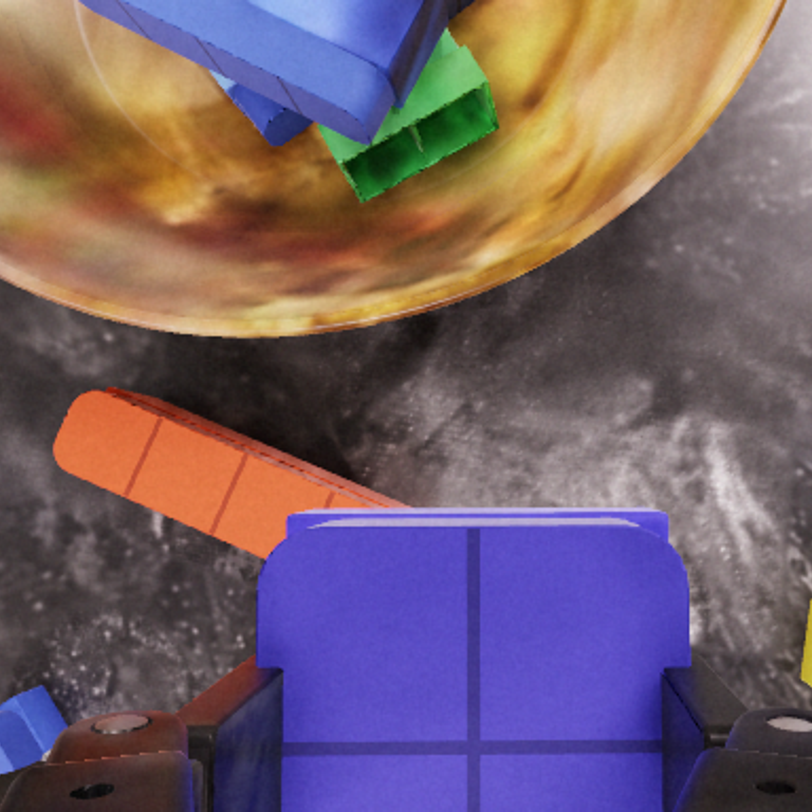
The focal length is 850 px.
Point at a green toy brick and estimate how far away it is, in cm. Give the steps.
Location: (438, 117)
Edges: (334, 158), (484, 72)
Apparent size = sqrt((484 - 334)^2 + (158 - 72)^2) = 173 px
Real size: about 6.3 cm
Distance = focal length * real size / apparent size = 850 * 6.3 / 173 = 31.0 cm
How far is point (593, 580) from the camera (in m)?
0.12
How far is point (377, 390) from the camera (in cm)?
33.8
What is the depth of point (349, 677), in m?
0.12
